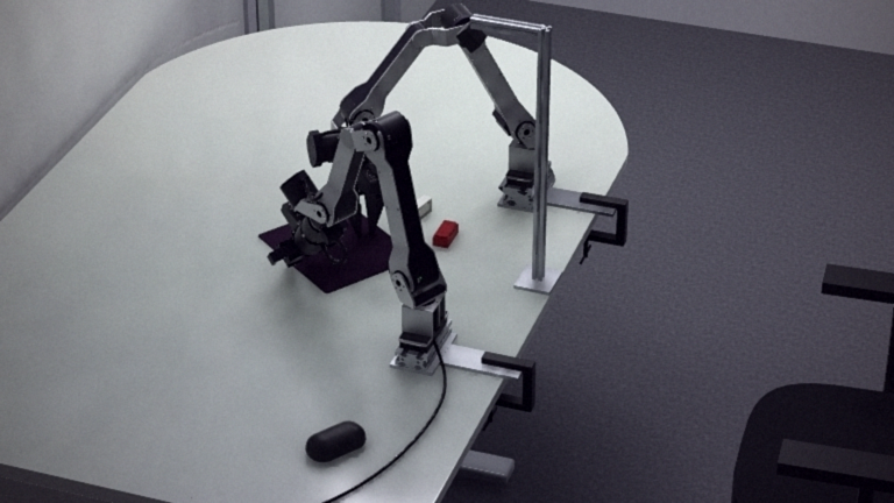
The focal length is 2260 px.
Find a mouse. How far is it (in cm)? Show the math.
Location: (353, 434)
Endpoints: (307, 454), (364, 429)
Size in pixels = √((364 - 307)² + (454 - 429)²) = 62 px
Physical size ≈ 10.5 cm
Distance = focal length · physical size / size in pixels = 2260 · 10.5 / 62 = 382.7 cm
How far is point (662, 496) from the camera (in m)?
4.84
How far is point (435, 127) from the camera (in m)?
4.70
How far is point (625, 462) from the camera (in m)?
4.95
